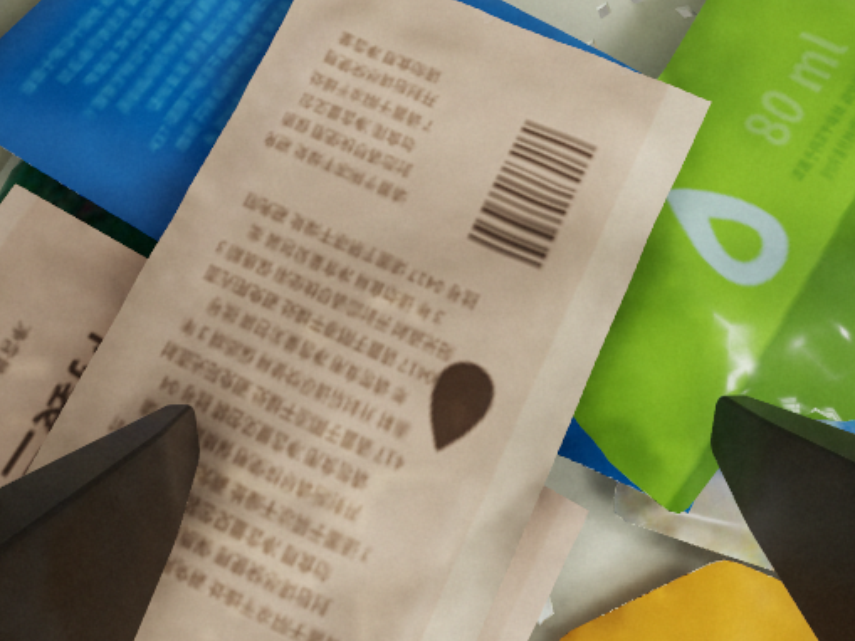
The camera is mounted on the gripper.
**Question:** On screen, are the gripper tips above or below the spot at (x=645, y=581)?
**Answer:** above

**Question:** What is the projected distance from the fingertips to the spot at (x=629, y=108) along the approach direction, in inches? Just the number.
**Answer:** 1.4

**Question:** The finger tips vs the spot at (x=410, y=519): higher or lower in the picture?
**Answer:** higher

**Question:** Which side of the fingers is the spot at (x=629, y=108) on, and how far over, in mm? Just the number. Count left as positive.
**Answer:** -36

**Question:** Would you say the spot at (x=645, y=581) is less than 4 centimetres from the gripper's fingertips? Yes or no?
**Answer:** no

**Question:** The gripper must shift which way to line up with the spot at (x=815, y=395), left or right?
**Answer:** right

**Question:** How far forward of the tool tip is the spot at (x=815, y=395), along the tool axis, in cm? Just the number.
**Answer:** 1.4

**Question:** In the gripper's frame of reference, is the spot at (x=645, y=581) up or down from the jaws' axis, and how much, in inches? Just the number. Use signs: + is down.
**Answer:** 1.6

